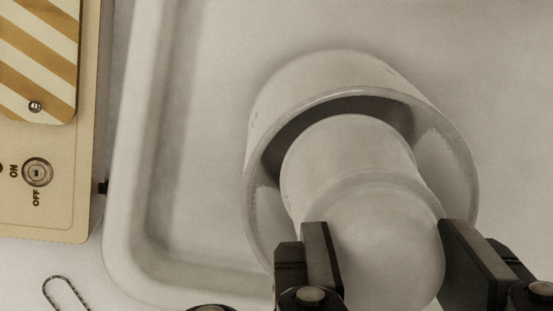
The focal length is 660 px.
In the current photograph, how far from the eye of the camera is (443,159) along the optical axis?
0.256m

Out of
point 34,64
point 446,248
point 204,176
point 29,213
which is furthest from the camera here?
point 204,176

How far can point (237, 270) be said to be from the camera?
328mm

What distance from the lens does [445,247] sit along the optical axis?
0.521 feet

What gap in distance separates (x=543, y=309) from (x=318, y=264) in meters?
0.044

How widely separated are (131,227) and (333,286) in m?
0.186

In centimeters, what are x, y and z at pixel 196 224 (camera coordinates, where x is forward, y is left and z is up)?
(32.6, 4.0, -3.4)

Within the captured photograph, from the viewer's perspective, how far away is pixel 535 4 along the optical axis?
0.982 feet

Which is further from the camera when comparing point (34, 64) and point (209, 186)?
point (209, 186)

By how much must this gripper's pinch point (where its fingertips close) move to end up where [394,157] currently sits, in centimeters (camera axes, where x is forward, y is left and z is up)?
(1.6, -0.7, 2.5)

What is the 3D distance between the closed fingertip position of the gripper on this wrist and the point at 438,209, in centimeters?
2.0

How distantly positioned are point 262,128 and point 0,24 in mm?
123

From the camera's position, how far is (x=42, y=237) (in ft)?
0.981

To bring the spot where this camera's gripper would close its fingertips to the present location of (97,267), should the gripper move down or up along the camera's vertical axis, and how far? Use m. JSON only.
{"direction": "down", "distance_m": 0.031}

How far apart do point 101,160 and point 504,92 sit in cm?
19.1

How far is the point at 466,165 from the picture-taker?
22.0 centimetres

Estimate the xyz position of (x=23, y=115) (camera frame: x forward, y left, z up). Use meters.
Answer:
(0.279, 0.107, 0.017)

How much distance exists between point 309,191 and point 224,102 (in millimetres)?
138

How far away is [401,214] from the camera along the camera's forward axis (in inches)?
6.08

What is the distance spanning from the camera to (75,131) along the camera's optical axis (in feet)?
0.939

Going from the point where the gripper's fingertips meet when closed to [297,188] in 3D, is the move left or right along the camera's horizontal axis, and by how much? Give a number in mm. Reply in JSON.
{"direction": "left", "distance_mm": 20}

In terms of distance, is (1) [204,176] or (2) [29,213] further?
(1) [204,176]

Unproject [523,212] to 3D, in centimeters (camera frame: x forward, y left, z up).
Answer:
(32.7, -12.2, -2.8)

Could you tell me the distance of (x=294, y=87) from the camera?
24.1cm

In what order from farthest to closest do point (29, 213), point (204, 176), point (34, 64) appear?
point (204, 176) > point (29, 213) > point (34, 64)

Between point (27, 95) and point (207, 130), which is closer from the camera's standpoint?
point (27, 95)

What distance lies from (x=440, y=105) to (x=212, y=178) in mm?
114
